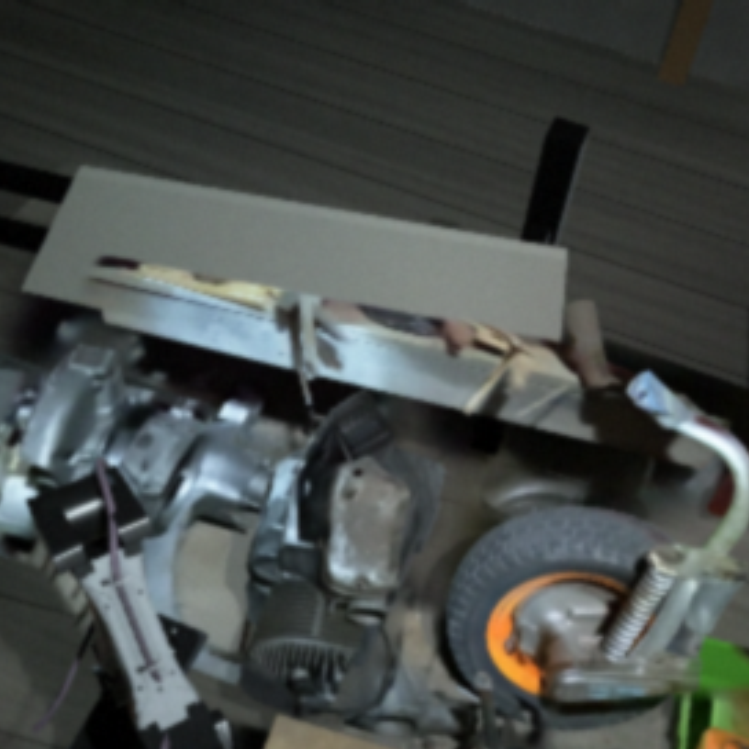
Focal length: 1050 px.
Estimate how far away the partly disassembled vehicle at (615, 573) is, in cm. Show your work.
Real size ~ 30.2 cm
Edge pixels: (548, 507), (699, 655)
Apparent size = sqrt((699 - 548)**2 + (655 - 507)**2) = 211 px
Distance from the camera = focal length * real size / apparent size = 1050 * 30.2 / 211 = 150.3 cm
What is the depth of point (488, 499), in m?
1.814
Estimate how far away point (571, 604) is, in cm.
145.5
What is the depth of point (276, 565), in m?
1.457
